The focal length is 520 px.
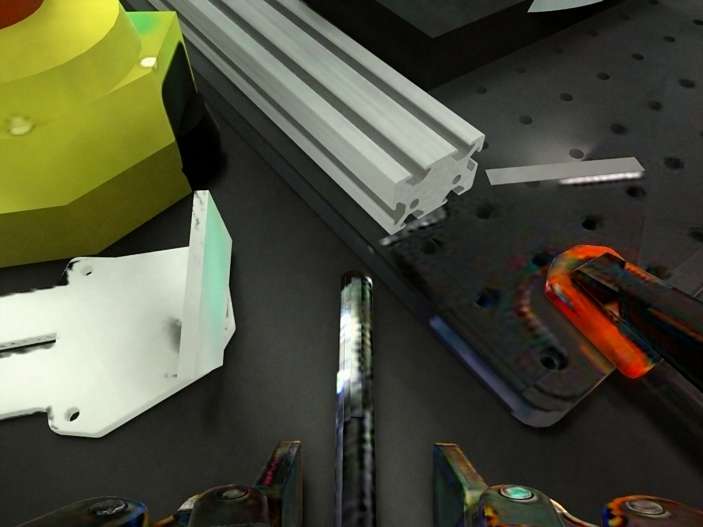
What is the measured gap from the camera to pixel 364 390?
143 mm

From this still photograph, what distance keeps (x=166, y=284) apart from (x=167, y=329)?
1.7cm

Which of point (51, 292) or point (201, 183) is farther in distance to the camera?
point (201, 183)

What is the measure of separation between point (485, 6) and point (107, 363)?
0.171m

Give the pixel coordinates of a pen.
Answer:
(352,409)

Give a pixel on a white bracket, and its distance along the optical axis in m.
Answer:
(176, 328), 0.161 m

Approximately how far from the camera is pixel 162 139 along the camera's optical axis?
0.582ft

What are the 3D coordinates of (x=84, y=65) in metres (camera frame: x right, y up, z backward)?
(-0.075, 0.056, -0.146)

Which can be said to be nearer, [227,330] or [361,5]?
[227,330]

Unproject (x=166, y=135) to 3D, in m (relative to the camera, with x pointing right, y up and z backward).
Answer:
(-0.063, 0.044, -0.178)

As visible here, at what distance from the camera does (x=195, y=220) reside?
14.4cm

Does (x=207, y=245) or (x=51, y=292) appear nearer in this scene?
(x=207, y=245)

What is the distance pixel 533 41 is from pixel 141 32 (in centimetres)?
14.6

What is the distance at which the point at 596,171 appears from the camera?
7.56 inches

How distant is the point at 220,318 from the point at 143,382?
28mm

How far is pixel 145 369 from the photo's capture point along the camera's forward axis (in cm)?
15.3

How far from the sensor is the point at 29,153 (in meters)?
0.146

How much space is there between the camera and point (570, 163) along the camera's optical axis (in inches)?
7.65

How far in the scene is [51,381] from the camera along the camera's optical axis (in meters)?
0.150
